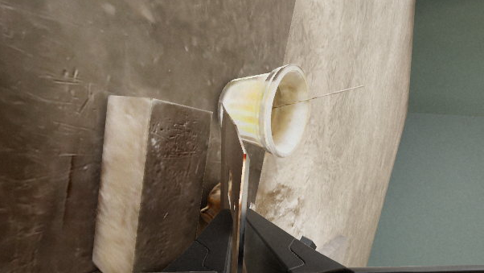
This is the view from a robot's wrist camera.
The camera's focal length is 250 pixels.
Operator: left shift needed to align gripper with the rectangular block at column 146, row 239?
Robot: Yes.
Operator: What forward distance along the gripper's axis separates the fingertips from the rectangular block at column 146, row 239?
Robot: 7.8 cm.
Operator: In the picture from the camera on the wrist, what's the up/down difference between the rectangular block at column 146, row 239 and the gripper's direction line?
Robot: 6.0 cm down.
